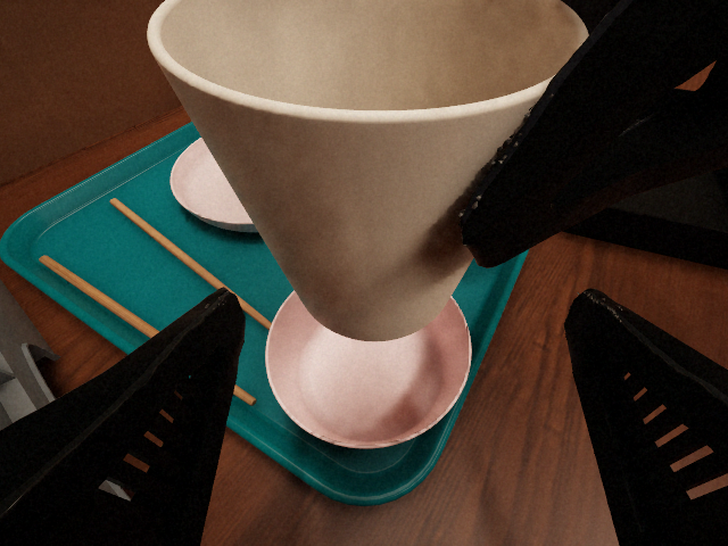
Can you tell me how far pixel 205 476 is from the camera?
0.273 feet

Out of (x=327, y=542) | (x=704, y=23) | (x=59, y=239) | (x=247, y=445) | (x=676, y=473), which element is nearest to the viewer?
(x=704, y=23)

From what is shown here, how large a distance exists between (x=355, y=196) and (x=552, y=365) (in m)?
0.245

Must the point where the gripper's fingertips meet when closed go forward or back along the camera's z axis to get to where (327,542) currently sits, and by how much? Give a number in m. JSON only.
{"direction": "forward", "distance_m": 0.092}

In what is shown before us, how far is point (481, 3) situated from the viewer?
8.1 centimetres

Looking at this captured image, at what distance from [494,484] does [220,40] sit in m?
0.238

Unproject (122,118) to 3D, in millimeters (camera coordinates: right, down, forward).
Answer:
(-298, -192, 452)

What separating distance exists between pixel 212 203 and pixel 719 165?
0.367 metres

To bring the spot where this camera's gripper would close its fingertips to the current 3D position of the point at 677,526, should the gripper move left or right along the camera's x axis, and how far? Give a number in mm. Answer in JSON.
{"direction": "right", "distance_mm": 50}

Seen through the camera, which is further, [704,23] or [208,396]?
[208,396]

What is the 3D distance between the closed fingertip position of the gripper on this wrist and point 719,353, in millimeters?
294

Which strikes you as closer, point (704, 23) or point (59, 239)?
point (704, 23)

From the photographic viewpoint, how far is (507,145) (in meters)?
0.048

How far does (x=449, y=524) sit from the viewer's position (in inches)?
7.38

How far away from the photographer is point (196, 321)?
0.077 metres

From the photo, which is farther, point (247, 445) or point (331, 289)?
point (247, 445)

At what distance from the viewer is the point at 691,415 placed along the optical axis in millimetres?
56

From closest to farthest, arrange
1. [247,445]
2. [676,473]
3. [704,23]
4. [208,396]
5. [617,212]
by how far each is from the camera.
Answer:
[704,23] < [676,473] < [208,396] < [247,445] < [617,212]

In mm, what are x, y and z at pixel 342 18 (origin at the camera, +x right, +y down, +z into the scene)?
(-5, -69, 94)

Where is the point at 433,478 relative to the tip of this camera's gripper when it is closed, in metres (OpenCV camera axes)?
(0.030, 0.113, 0.106)

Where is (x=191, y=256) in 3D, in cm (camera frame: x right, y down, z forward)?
(-15.0, -1.5, 31.4)

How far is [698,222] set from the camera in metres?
0.315

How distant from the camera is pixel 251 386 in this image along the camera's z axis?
23.8 centimetres

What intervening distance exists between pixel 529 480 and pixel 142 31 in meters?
0.587

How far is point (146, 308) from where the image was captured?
0.927 ft

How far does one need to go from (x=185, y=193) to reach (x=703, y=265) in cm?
49.1

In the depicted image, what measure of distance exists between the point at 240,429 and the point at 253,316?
84 millimetres
